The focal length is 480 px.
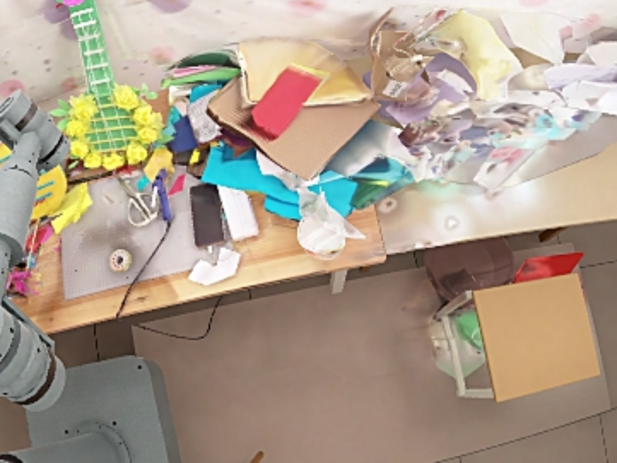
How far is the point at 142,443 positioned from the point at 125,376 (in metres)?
0.217

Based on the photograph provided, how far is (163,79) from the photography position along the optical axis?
118.5cm

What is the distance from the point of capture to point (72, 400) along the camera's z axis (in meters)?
1.390

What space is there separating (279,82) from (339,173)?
0.878 feet

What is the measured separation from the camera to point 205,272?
1.118m

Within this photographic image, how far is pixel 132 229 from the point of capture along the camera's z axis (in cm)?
116.2

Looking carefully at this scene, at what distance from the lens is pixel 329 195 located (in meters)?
1.137

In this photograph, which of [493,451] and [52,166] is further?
[493,451]

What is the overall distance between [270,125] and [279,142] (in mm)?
50

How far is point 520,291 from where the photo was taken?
1.390 m

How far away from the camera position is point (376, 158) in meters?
1.175

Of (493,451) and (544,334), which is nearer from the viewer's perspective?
(544,334)

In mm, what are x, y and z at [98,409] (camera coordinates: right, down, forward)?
(-692, 534, 1381)

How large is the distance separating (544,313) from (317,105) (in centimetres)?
92.8

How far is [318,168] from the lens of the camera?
1075mm

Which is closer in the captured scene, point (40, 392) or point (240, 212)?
point (40, 392)

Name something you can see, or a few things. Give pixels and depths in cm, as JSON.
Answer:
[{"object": "red rectangle", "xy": [269, 108], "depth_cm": 111.4}, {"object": "pale yellow packaging", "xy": [344, 91], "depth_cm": 116.5}, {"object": "translucent container", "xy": [320, 221], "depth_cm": 103.1}, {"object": "grey cutting mat", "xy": [105, 214], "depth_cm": 117.7}, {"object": "green guitar", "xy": [96, 130], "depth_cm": 113.4}, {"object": "cardboard sheets", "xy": [306, 154], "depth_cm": 108.6}]

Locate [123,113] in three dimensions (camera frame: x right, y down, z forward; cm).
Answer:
(-45.2, -30.2, 111.9)
